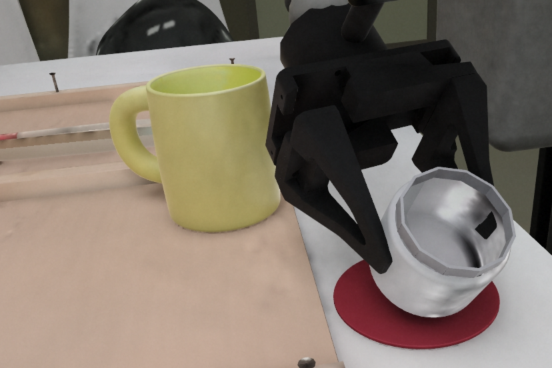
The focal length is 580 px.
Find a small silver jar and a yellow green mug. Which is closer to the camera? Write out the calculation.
Small silver jar: at (443, 265), depth ≈ 24.9 cm
Yellow green mug: at (195, 148), depth ≈ 36.0 cm
Depths: 24.9 < 36.0
Closer to the camera: small silver jar
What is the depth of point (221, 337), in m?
0.292
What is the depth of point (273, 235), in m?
0.381
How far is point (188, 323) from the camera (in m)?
0.304
